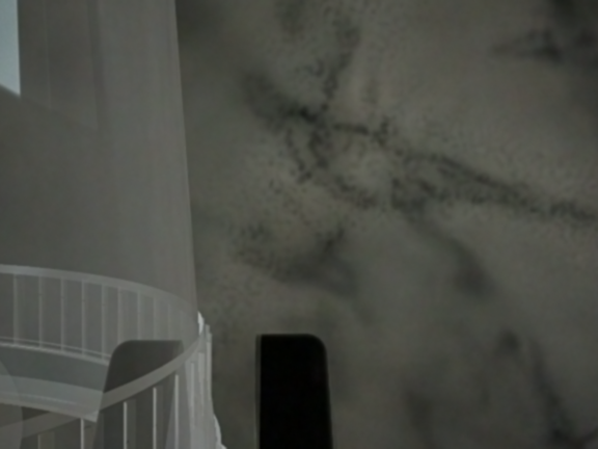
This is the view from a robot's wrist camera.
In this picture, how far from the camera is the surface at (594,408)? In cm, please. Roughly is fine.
about 22 centimeters
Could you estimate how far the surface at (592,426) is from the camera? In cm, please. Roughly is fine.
about 22 centimeters
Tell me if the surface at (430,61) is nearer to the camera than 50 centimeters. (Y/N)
Y
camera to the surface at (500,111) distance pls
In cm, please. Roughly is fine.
about 22 centimeters
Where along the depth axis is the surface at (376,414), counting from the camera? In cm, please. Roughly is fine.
about 21 centimeters
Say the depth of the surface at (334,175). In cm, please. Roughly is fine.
about 21 centimeters
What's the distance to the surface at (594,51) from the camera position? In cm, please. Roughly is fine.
about 22 centimeters
